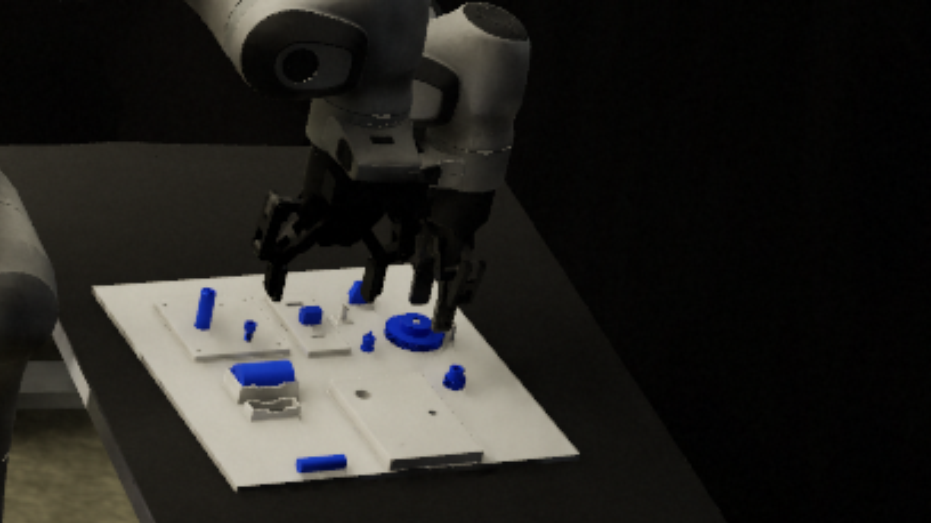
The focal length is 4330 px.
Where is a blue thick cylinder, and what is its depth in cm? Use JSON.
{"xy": [265, 377], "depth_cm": 435.2}
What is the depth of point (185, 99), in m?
5.50
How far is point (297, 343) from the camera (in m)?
4.47
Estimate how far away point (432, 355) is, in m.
4.50
